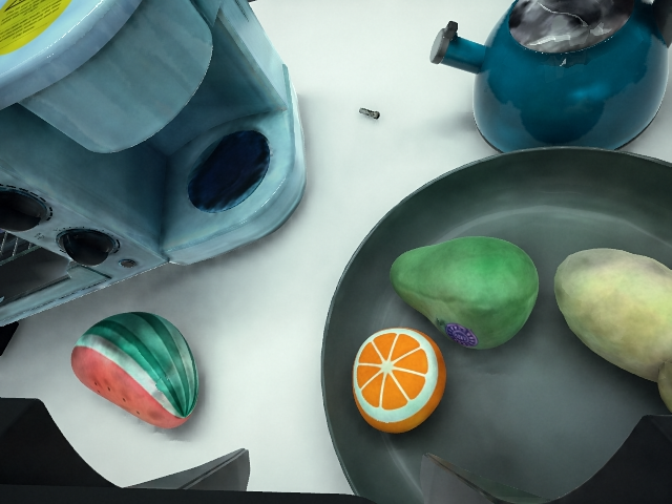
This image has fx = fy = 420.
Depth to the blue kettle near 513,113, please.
27.5 centimetres.
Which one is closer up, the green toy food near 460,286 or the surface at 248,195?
The green toy food near 460,286.
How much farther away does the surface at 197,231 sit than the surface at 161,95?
11.1 centimetres.
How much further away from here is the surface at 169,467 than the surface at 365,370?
7.4 centimetres.
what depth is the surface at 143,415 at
29.4 centimetres.
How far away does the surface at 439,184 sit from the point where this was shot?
28.1 centimetres.
